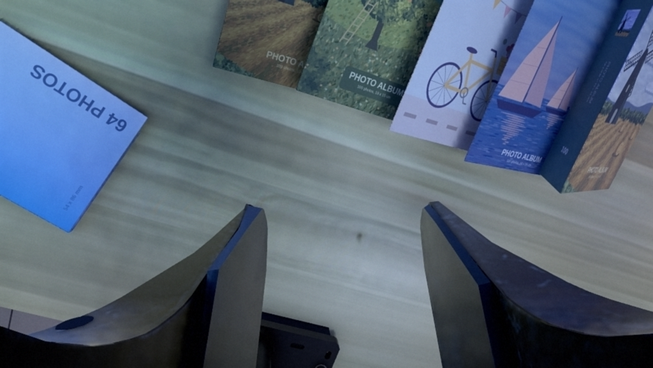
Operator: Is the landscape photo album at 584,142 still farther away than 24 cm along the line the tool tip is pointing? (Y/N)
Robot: N.
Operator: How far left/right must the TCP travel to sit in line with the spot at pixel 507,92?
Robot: 13.8 cm right.
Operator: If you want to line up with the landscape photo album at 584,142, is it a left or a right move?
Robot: Right.
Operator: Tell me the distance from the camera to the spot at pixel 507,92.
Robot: Roughly 39.3 cm.
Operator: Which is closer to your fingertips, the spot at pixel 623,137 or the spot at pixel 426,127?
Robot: The spot at pixel 426,127.
